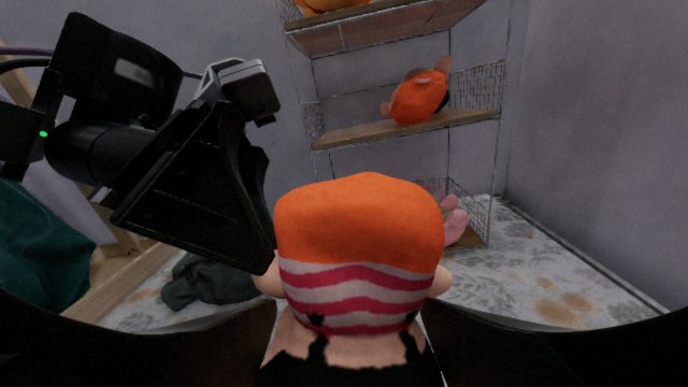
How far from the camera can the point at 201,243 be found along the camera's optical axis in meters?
0.125

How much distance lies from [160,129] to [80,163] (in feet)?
0.249

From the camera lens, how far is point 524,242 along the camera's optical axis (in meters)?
0.422

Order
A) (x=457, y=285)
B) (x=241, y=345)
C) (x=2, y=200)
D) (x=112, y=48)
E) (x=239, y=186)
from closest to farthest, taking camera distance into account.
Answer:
(x=241, y=345) < (x=239, y=186) < (x=112, y=48) < (x=457, y=285) < (x=2, y=200)

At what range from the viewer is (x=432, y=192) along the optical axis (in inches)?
18.57

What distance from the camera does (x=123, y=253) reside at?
62.8cm

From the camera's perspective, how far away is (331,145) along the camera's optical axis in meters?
0.357

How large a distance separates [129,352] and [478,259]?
47.2 centimetres

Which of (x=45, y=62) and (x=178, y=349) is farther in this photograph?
(x=45, y=62)

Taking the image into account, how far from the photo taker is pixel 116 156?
0.149 m

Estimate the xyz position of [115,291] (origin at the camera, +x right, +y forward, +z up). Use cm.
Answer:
(-47.9, 45.6, -20.6)

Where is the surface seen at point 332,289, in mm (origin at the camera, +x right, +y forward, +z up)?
(-5, 88, -39)

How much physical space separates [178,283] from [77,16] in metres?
0.472

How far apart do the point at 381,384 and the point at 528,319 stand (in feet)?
1.063

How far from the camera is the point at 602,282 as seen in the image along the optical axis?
1.057 feet

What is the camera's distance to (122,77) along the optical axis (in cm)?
16.8

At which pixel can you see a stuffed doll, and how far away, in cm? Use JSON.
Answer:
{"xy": [416, 88], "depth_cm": 32.9}

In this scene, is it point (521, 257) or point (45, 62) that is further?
point (521, 257)
